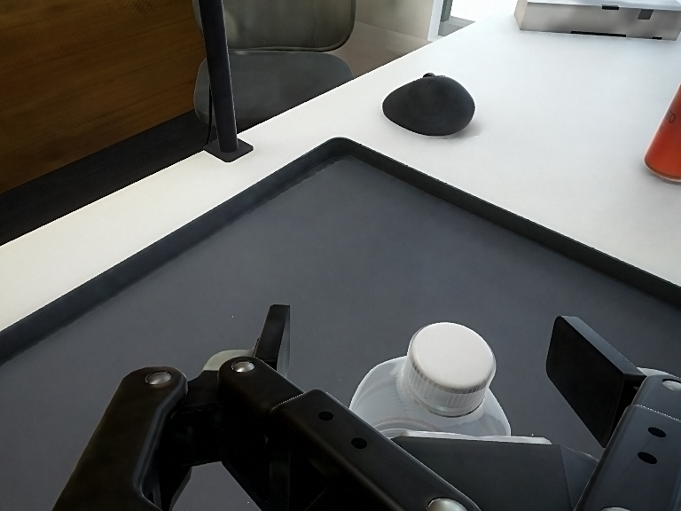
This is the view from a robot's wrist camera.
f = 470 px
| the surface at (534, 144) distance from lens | 65.5 centimeters. |
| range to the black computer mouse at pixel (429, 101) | 63.9 centimeters. |
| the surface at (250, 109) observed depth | 125.6 centimeters. |
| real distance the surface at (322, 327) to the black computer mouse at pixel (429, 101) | 38.0 centimeters. |
